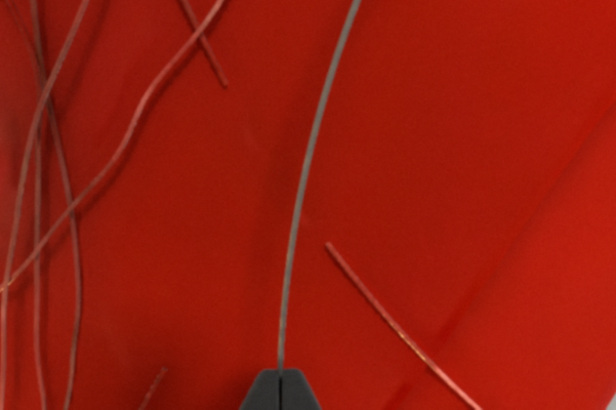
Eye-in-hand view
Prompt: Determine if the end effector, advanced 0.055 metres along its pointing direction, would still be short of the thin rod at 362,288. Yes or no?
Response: no

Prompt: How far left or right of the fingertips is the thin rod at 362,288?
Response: 1.7 centimetres right

